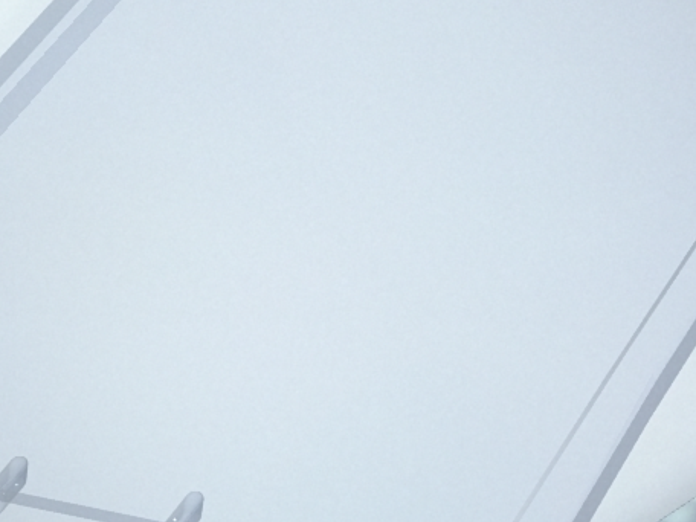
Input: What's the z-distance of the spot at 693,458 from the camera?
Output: Somewhere near 28.1in.
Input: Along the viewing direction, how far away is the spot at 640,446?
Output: It's about 28.2in away.
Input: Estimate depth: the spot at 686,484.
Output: That's 27.8in.
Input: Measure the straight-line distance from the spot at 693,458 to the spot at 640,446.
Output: About 0.5in.
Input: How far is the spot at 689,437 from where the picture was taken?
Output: It's about 28.3in away.
